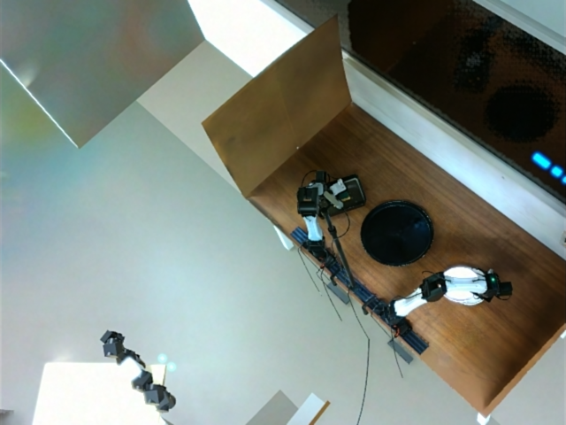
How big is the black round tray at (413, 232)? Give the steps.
Actual size ≈ 36.4 cm
Edge pixels: (360, 233), (434, 233)
Size in pixels = 434 - 360 = 74 px
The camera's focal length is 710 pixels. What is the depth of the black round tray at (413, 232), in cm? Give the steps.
Depth = focal length · actual size / size in pixels = 710 · 36.4 / 74 = 349.2 cm
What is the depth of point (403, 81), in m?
3.376
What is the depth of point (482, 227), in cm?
346.6
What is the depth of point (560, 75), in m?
2.411
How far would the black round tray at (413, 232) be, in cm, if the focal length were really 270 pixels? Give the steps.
Depth = focal length · actual size / size in pixels = 270 · 36.4 / 74 = 132.8 cm
